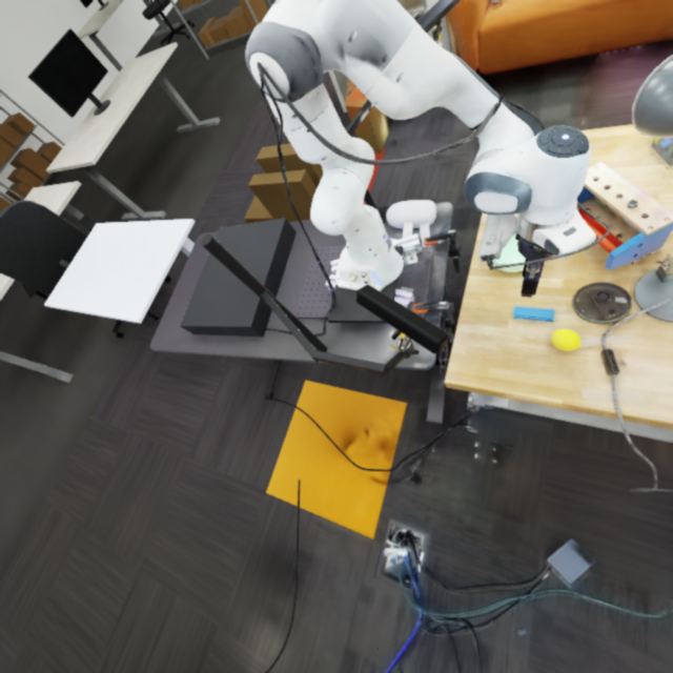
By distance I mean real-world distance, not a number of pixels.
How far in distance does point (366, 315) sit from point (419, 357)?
0.197 metres

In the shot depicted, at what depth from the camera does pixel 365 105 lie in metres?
1.073

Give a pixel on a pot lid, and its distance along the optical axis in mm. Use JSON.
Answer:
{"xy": [598, 299], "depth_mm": 868}

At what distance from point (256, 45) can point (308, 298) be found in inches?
32.09

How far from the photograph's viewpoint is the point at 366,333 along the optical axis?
3.699 feet

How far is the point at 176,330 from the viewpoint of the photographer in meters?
1.498

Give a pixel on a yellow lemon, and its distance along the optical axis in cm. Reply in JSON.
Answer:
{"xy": [565, 340], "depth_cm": 84.9}

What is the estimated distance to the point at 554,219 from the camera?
596mm

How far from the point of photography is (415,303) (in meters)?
1.091

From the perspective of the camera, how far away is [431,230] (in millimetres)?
1202

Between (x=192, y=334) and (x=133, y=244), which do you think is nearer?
(x=192, y=334)

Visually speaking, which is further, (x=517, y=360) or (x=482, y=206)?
(x=517, y=360)

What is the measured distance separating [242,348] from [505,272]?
35.88 inches

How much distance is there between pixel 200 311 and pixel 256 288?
0.633m

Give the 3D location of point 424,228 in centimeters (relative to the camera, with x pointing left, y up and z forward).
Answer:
(-29.1, 35.7, 117.7)

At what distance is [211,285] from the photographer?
140.7 centimetres

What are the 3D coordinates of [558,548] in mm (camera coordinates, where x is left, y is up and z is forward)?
(-820, -781, 1309)

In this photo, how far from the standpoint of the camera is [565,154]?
0.507 meters

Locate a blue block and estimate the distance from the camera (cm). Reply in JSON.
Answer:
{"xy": [525, 313], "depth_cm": 94.9}

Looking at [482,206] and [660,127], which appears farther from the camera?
[660,127]
